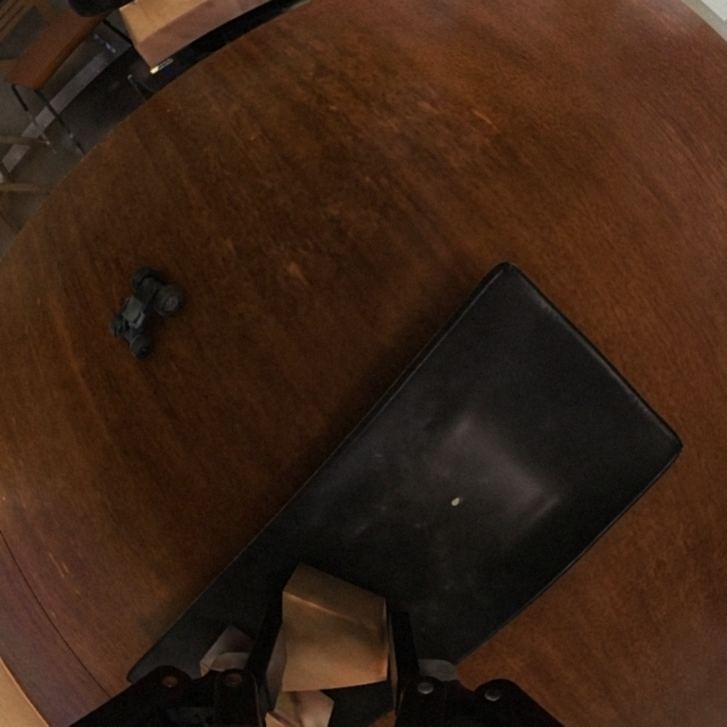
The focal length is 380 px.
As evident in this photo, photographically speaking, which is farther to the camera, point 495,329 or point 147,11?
point 147,11

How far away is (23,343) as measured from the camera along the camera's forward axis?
0.170 metres

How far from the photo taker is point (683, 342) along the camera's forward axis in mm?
137

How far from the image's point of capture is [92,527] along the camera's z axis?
0.157 m

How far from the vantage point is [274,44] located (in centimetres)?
16.9

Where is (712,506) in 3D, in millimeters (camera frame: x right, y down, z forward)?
(185, 76, 129)

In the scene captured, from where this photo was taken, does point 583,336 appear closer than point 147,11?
Yes

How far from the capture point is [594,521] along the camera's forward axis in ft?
0.382

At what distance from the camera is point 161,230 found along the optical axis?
6.45 inches

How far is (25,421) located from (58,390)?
4.3 centimetres

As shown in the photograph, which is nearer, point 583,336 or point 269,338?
point 583,336

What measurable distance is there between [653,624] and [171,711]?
0.738 feet

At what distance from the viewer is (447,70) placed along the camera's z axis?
0.516 ft

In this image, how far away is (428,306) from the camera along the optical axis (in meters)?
0.150

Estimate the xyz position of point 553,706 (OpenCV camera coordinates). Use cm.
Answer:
(10.5, 18.9, 12.8)

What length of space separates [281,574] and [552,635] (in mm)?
133

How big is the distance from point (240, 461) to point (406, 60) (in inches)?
8.72
